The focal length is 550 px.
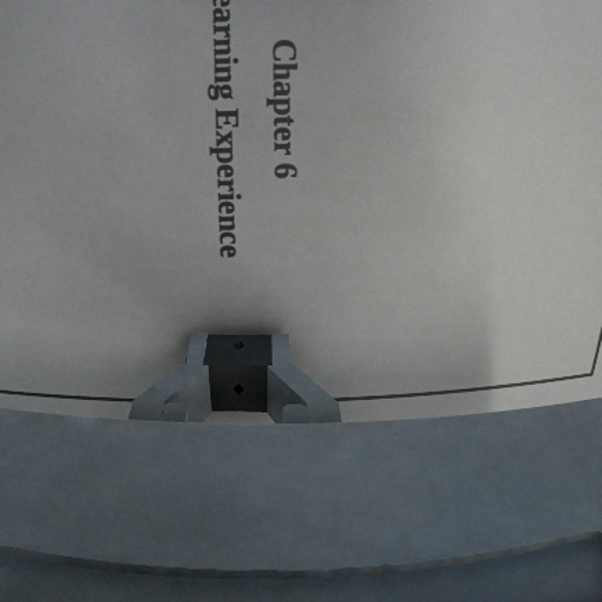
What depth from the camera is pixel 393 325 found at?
0.569 ft

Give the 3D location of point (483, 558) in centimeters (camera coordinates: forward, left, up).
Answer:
(9.0, -3.3, -4.8)

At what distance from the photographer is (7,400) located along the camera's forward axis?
0.581ft

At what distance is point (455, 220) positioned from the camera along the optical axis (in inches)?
6.33

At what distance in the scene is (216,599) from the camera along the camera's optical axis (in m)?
0.08

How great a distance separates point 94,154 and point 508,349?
0.15 m

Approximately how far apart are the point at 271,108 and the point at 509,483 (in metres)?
0.11

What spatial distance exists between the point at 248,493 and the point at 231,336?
6.5 centimetres

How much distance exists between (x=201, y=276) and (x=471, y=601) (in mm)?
116

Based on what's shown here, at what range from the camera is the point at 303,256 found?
162 mm

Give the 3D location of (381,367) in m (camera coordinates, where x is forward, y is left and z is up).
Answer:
(0.179, -0.026, -0.022)

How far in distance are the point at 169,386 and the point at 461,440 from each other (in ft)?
0.24

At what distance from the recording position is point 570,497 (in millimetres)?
98

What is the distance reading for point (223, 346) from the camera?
0.15 m

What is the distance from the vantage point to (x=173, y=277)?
16.2 cm

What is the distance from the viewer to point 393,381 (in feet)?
0.60

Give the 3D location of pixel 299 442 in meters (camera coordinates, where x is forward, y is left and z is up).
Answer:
(0.112, 0.000, -0.029)
